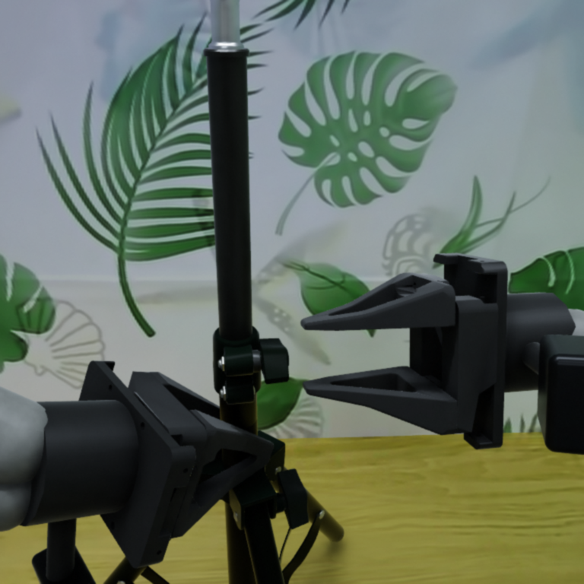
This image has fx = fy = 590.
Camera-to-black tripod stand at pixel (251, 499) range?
347 mm.
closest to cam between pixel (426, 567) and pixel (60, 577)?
Pixel (60, 577).
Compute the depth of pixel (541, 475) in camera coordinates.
642 mm.
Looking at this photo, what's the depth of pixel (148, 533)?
275 mm.
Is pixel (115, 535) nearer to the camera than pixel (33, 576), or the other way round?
Pixel (115, 535).
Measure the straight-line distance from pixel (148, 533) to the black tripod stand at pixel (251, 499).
84 mm.
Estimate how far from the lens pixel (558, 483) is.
632 mm.
